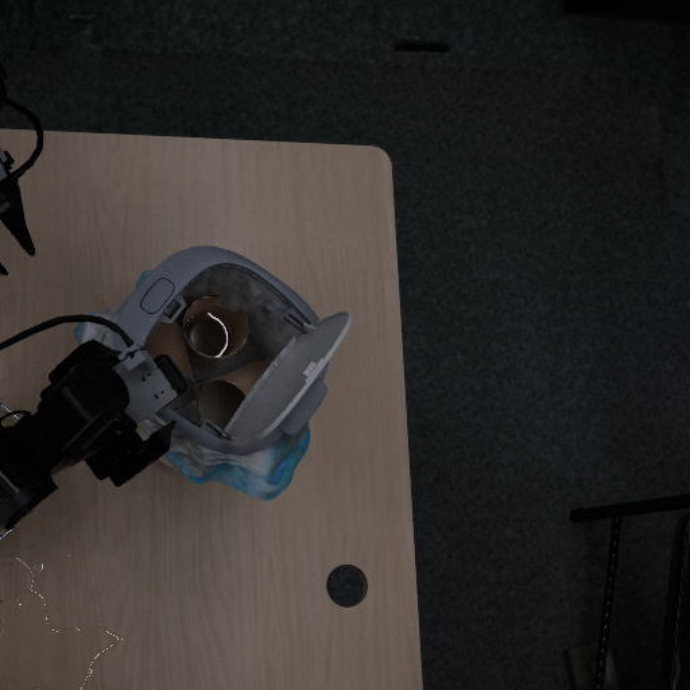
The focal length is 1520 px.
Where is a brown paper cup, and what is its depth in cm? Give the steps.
Position in the image: (225, 329)
Endpoints: (207, 295), (223, 358)
Size in pixels = sqrt((223 - 207)^2 + (358 - 295)^2) = 65 px
Physical size ≈ 7.2 cm
Distance = focal length * physical size / size in pixels = 1520 * 7.2 / 65 = 168.4 cm
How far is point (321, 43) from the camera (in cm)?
264.2
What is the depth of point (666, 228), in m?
2.734
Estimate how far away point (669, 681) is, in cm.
212.6
